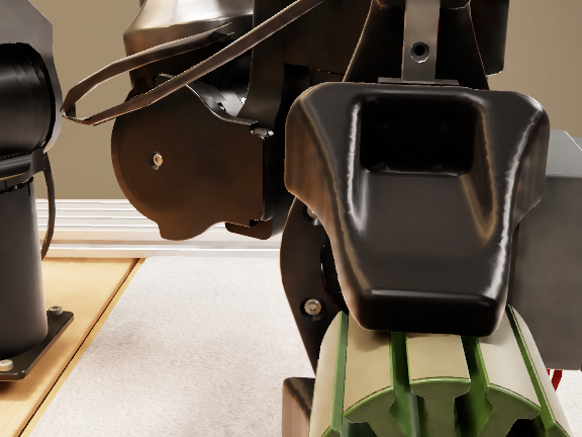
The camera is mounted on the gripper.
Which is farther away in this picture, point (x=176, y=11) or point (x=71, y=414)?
Point (x=71, y=414)

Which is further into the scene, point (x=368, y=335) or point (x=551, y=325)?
Point (x=551, y=325)

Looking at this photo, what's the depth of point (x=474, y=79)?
~20.7 centimetres

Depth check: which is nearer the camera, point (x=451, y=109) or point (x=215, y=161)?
Point (x=451, y=109)

